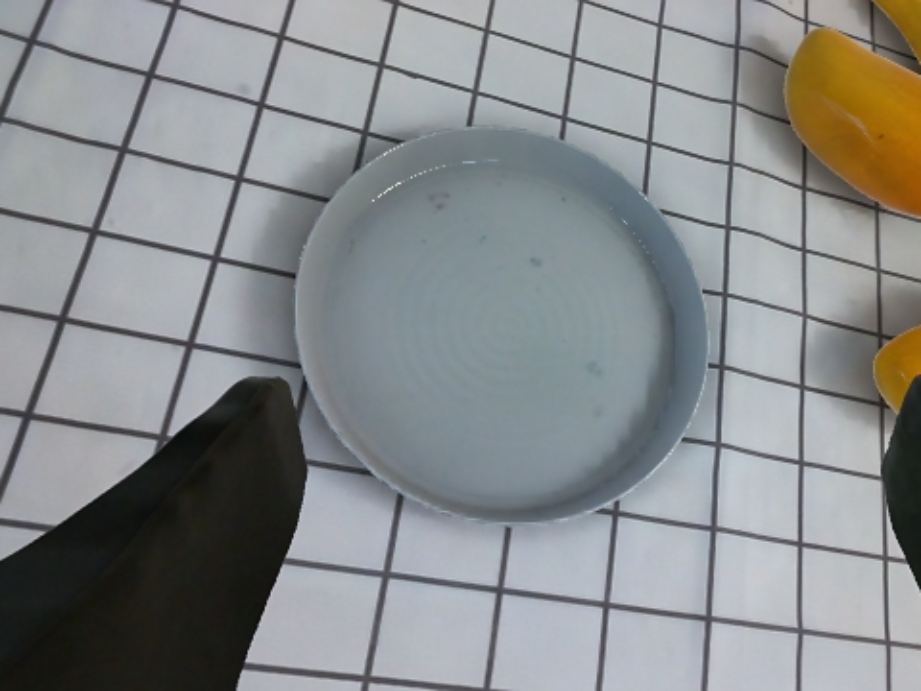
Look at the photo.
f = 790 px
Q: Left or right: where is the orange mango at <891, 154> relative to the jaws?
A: Should be right.
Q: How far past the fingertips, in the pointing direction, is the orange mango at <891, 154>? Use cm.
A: 29.5 centimeters in the pointing direction.
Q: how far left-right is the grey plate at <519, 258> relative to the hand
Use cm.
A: It comes to 2.5 centimeters to the left.
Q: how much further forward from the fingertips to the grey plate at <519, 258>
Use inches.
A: Looks like 9.2 inches.
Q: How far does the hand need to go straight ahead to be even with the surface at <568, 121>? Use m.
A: The surface at <568, 121>: 0.307 meters.
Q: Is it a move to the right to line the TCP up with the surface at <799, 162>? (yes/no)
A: yes
